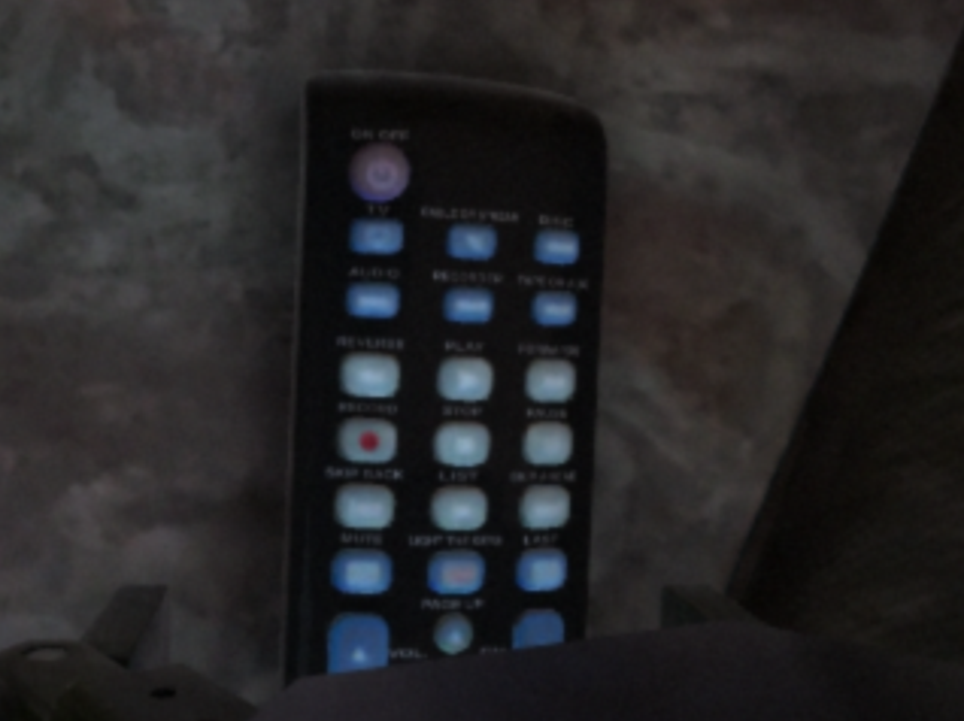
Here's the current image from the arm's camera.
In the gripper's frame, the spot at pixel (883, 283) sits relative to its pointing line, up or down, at 0.054 m up.
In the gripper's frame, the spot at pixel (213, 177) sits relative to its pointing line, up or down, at 0.070 m up.
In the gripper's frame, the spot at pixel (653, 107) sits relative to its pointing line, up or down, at 0.084 m up.
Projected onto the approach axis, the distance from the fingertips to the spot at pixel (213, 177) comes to 0.021 m.
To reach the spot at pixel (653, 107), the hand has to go right.
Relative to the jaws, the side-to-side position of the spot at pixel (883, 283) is 0.100 m right.
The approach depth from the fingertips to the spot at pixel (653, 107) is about 0.039 m.
